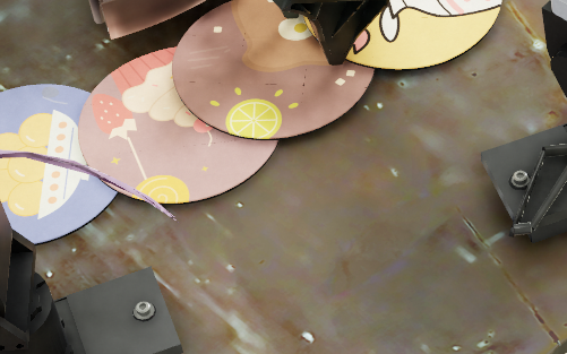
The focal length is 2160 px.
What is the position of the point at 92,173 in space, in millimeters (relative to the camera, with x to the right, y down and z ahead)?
(-129, -2, 1460)

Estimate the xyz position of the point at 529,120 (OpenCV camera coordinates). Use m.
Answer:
(0.184, -0.043, 1.625)

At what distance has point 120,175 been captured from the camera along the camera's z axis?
1.632 meters

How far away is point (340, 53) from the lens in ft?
5.462

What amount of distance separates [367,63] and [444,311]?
0.780ft

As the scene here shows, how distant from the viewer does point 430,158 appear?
1614 mm

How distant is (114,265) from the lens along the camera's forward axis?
1588 mm

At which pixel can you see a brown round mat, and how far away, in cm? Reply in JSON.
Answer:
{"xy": [224, 63], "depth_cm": 168.8}

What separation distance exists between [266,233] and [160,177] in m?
0.099

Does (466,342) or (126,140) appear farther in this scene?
(126,140)

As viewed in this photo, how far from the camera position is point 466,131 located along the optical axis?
1.626 m

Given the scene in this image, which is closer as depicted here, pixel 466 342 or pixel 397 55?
pixel 466 342

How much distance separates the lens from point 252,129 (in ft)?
5.385

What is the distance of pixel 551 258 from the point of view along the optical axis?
5.063ft

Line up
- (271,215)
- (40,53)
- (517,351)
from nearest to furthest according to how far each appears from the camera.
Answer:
(517,351), (271,215), (40,53)

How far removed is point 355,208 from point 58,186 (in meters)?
0.229

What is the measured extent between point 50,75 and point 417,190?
0.321 meters

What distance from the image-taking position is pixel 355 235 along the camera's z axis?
1.577 metres
